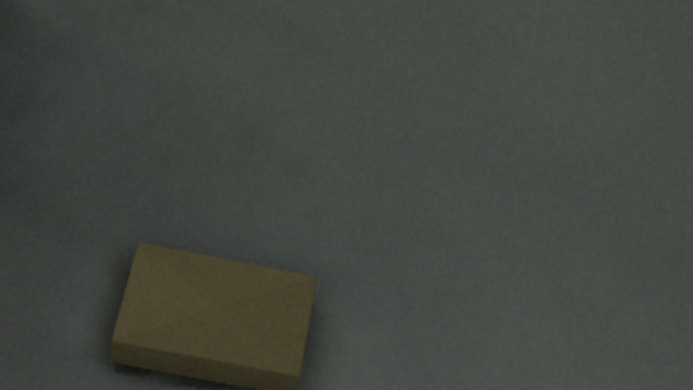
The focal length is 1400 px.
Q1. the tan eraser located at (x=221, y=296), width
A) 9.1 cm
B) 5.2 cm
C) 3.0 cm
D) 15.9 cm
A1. B

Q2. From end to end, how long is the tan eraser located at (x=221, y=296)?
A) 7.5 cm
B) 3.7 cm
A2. A

